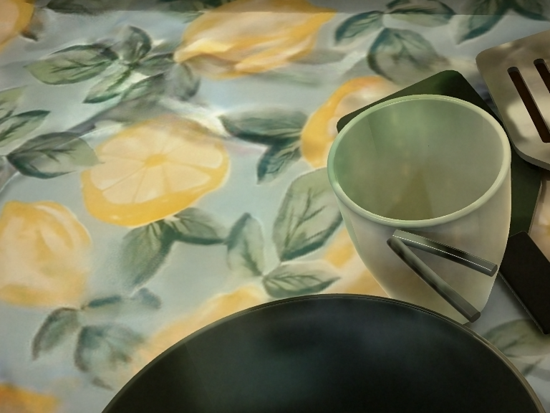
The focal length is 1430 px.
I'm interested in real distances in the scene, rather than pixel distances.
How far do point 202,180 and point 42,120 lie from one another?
0.377 ft

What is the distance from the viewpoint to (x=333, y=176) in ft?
1.960

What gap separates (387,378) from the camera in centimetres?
59.4

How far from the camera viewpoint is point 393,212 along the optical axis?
65.4 cm

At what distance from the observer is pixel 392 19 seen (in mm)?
799

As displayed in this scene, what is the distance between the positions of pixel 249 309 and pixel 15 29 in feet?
1.199

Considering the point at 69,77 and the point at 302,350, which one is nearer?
the point at 302,350

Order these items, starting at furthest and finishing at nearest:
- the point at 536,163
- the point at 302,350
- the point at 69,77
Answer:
the point at 69,77 > the point at 536,163 > the point at 302,350

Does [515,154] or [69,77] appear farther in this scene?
[69,77]

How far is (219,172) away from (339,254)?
0.091 metres

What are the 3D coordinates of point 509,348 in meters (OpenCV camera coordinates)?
(0.104, 0.063, 0.636)

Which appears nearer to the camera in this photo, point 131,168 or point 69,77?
point 131,168

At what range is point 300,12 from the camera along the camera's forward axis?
0.820m

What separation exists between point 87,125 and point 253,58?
10.0 cm

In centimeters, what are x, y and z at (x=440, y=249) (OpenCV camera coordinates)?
(6.5, 1.7, 56.2)

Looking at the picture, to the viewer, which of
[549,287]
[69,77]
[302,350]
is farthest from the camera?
[69,77]

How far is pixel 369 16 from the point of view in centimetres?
80.5

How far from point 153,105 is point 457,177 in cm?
21.7

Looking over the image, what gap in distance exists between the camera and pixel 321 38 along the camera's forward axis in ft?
2.628

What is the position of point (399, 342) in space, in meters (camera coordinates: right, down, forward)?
(0.050, 0.054, 0.572)

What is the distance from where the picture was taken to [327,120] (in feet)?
2.482

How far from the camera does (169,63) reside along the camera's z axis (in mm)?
814

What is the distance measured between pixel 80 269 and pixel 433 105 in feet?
0.692
